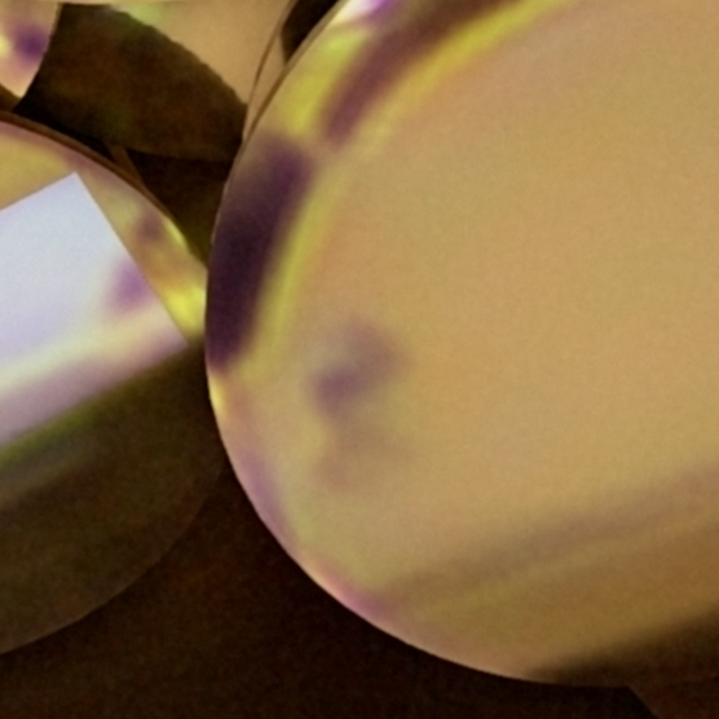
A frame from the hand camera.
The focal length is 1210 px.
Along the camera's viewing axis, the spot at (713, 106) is 0.065 meters out.
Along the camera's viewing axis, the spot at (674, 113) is 0.065 meters out.
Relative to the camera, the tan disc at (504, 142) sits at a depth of 0.065 meters.
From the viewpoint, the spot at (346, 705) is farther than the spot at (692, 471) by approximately 0.036 meters.
